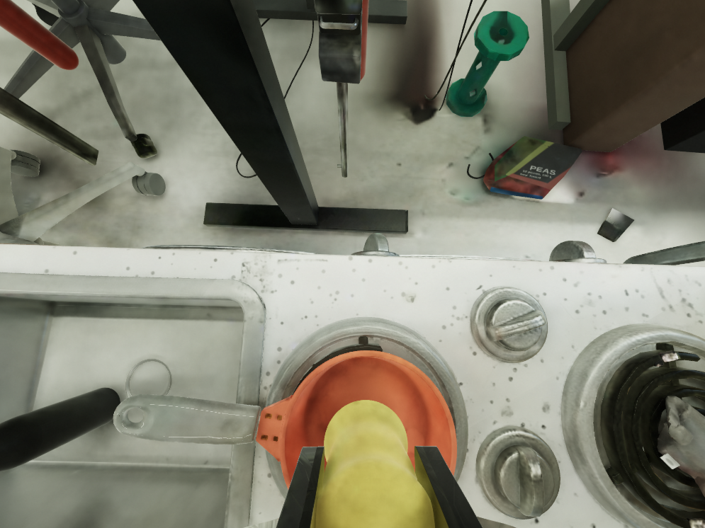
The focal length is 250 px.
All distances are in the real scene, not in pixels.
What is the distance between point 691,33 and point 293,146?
0.861 metres

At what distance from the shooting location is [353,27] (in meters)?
0.117

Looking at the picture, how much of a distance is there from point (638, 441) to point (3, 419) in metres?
0.477

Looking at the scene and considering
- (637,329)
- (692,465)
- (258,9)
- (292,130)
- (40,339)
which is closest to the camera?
(692,465)

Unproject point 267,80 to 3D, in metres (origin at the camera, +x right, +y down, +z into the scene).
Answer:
(-0.097, -0.209, 0.286)

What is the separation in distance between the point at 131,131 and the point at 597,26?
4.603 ft

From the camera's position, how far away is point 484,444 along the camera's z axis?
0.166m

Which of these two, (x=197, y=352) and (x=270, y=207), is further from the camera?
(x=270, y=207)

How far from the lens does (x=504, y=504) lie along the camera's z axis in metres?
0.159

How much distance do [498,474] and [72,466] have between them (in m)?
0.349

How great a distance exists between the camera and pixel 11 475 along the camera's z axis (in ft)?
0.684

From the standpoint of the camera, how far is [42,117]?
215 millimetres

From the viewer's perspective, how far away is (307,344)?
16.7 centimetres

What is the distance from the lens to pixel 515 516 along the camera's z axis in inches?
6.21

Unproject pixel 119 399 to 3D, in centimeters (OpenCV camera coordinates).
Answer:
(-21.6, 12.5, 23.0)

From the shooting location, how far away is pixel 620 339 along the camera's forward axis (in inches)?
6.75

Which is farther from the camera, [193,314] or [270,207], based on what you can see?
[270,207]
